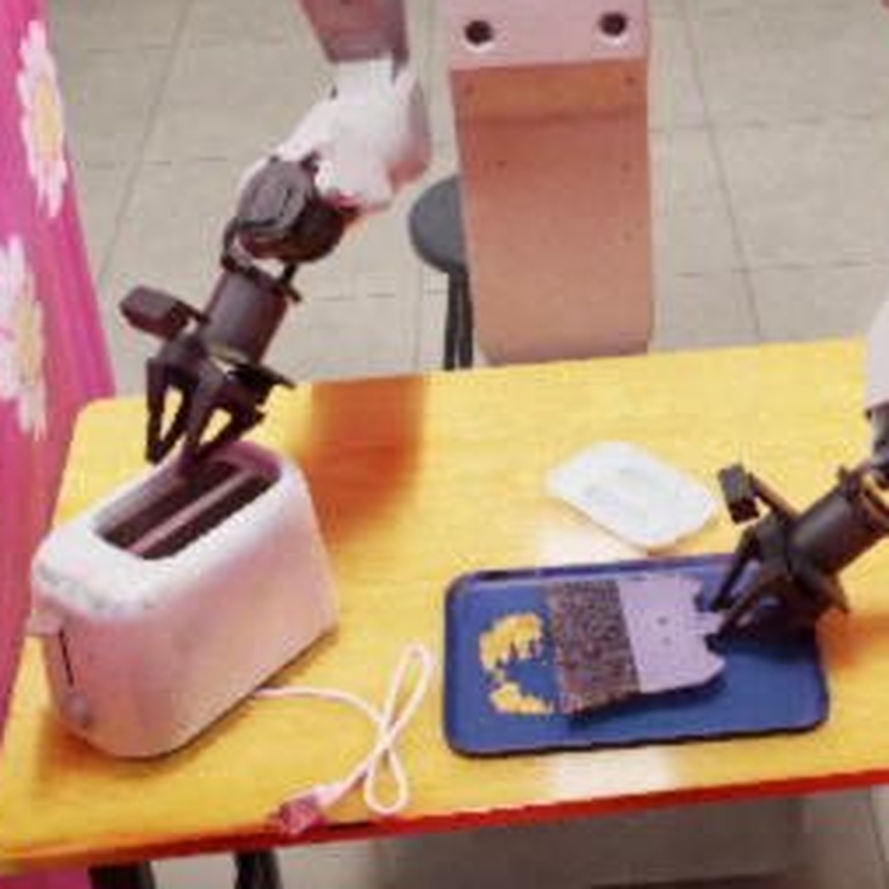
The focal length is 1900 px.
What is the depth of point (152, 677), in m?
1.43
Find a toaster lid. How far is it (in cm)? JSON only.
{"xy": [635, 491], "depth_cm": 173.1}
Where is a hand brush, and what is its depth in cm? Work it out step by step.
Position in the image: (589, 663)
Edge pixels: (553, 651), (716, 628)
Size in the image = sqrt((716 - 553)^2 + (651 - 628)^2) = 165 px
Physical size ≈ 13.5 cm
Depth = focal length * physical size / size in the image = 1900 * 13.5 / 165 = 155.5 cm
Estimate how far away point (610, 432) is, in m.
1.83
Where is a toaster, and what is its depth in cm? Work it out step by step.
Position in the image: (169, 579)
Edge pixels: (49, 686), (312, 511)
Size in the image = sqrt((312 - 49)^2 + (686 - 511)^2) = 316 px
Physical size ≈ 23.9 cm
Depth = focal length * physical size / size in the image = 1900 * 23.9 / 316 = 143.7 cm
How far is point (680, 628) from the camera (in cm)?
155.9
